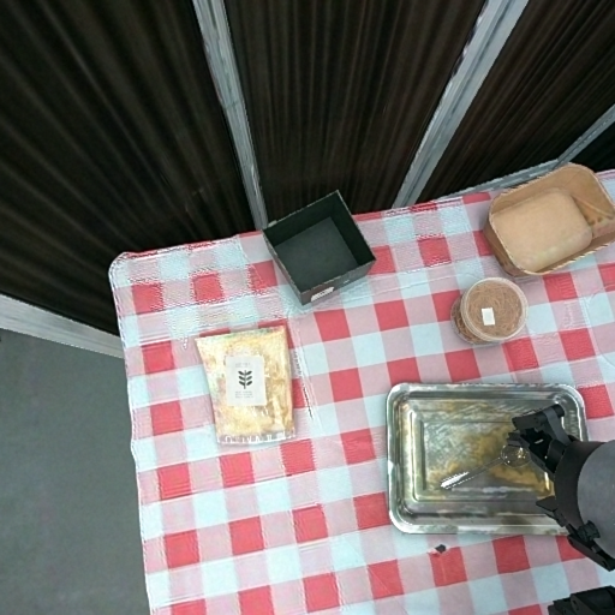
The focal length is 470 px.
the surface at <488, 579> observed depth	23.2 inches
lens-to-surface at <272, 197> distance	42.8 inches
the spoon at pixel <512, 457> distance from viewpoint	24.3 inches
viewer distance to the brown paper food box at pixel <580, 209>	26.9 inches
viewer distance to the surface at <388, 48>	27.1 inches
